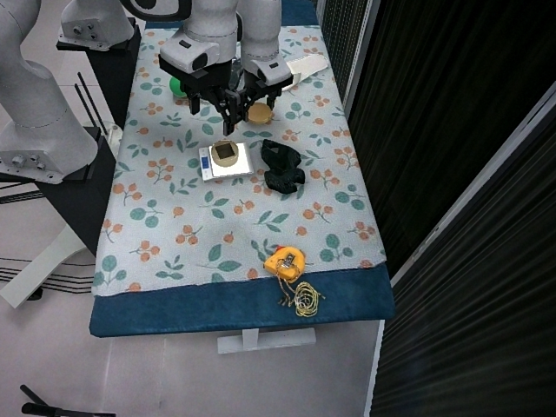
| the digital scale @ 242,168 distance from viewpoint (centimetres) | 89.7 |
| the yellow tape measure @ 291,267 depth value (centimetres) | 74.4 |
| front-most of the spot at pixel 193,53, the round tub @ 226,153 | spot at pixel 193,53 |
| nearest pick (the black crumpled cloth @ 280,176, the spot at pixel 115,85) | black crumpled cloth @ 280,176 |
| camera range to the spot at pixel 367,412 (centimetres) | 121.7 |
